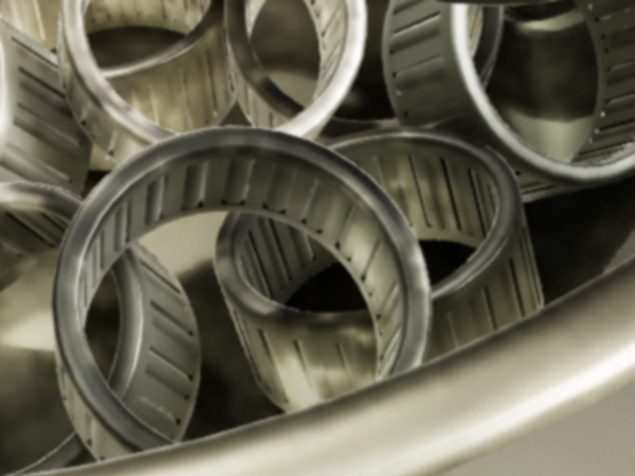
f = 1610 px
[INFO] the surface at x=85, y=60 distance to camera: 176 millimetres
[INFO] camera range to the surface at x=40, y=175: 185 millimetres
[INFO] d(the surface at x=347, y=47, the surface at x=47, y=32): 67 millimetres
[INFO] distance camera to the surface at x=579, y=431: 185 millimetres
[INFO] lens-to-surface at x=347, y=47 distance: 182 millimetres
[INFO] the surface at x=127, y=87 camera distance: 206 millimetres
